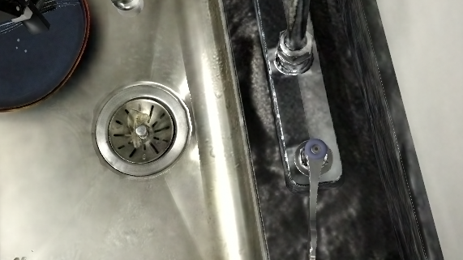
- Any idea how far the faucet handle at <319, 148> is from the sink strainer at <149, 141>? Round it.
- Just about 0.31 meters.
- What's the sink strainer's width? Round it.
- Something like 0.08 meters.
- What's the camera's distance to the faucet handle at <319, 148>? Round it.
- 0.63 meters, roughly.
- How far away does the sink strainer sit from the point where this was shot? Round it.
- Somewhere near 0.90 meters.
